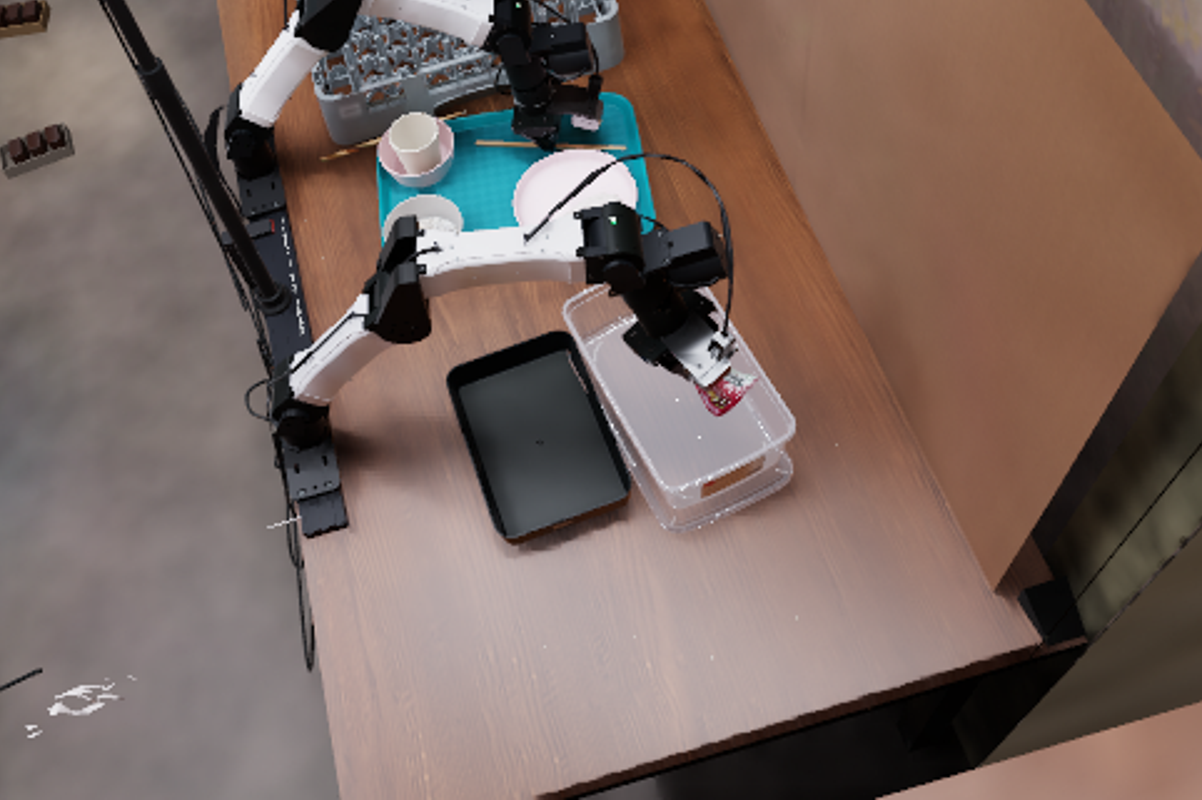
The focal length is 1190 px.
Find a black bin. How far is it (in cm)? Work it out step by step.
Position in the image: (507, 402)
Edges: (471, 460), (603, 412)
Size in the image = sqrt((603 - 471)^2 + (460 - 412)^2) = 140 px
True size: about 18.8 cm
Distance from the camera = focal length * true size / size in the image = 1190 * 18.8 / 140 = 159.8 cm
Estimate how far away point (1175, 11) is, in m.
0.889
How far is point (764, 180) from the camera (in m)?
1.764
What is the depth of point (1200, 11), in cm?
86.1
